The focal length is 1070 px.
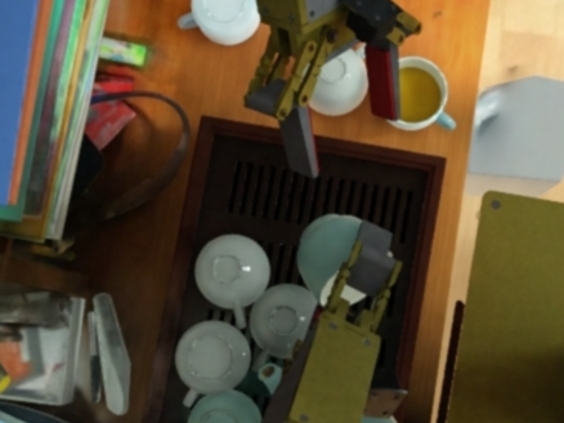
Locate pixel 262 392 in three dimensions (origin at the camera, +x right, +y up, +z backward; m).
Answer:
(-0.017, -0.157, -0.936)

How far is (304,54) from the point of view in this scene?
68.3 centimetres

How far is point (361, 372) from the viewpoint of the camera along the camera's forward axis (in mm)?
622

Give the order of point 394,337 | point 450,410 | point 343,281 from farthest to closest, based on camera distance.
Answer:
point 450,410 → point 394,337 → point 343,281

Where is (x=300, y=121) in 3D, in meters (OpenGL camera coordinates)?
(0.012, 0.059, -0.708)

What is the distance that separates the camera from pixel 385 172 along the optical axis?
95.1 cm

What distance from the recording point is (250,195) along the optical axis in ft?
3.135

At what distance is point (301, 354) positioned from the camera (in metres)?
0.649

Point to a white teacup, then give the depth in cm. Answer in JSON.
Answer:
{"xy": [206, 351], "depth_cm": 90.3}

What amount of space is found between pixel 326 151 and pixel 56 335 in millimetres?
286

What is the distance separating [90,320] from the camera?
38.87 inches

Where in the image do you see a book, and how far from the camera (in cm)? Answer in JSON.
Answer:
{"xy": [37, 167], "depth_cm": 74.5}

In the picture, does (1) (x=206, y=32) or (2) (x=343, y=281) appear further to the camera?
(1) (x=206, y=32)

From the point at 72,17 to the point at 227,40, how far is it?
0.867 feet

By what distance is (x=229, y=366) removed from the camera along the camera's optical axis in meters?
0.899

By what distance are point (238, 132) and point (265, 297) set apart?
152mm

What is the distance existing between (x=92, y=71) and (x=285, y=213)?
0.781ft

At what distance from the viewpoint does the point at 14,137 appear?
0.718 m

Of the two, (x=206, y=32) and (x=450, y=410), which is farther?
(x=450, y=410)
